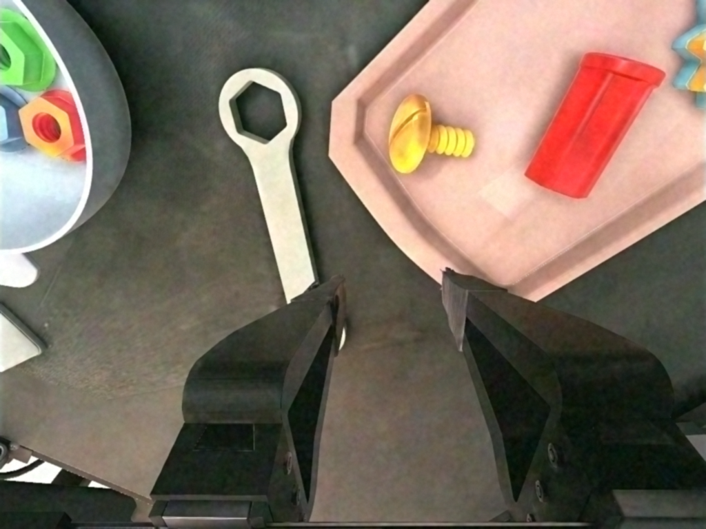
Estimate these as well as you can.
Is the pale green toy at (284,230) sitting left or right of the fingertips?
left
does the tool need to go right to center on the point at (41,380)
no
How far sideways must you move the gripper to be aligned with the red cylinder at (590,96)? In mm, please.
74 mm to the right
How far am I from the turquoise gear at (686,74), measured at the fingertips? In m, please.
0.148 m
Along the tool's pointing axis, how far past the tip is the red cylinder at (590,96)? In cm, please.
4.0 cm
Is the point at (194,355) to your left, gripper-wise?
yes
